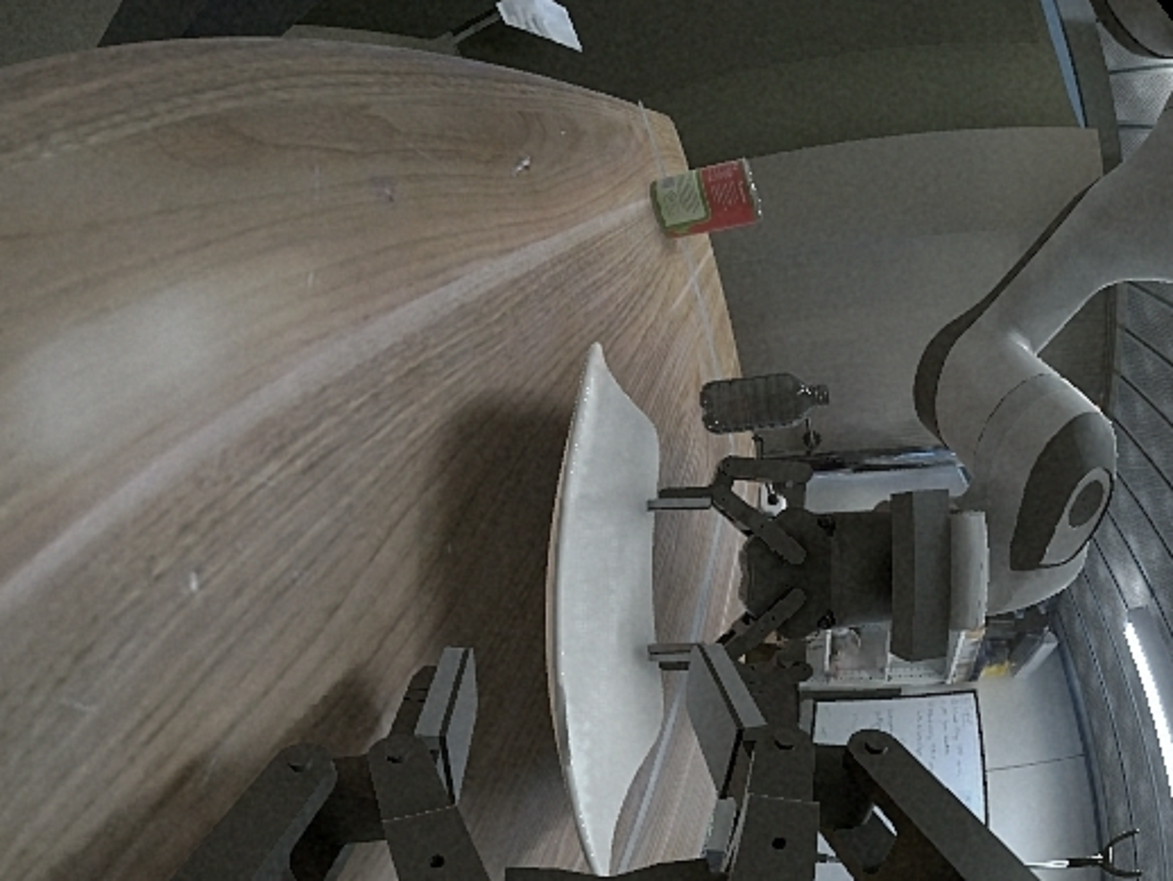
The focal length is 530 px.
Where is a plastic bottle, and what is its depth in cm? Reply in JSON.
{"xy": [786, 397], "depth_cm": 48.3}
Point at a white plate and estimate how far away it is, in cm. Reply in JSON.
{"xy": [621, 467], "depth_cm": 29.4}
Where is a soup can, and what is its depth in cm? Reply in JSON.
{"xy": [687, 200], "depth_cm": 44.9}
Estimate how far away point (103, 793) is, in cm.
6.7
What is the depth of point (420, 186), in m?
0.178
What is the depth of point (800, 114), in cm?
137.2
